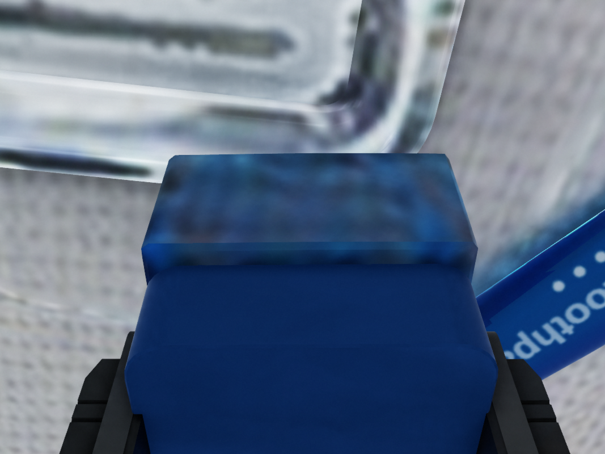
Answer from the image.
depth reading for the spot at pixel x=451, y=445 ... 123 mm
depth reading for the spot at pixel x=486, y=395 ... 115 mm
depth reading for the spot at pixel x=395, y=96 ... 189 mm
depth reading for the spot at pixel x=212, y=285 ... 119 mm
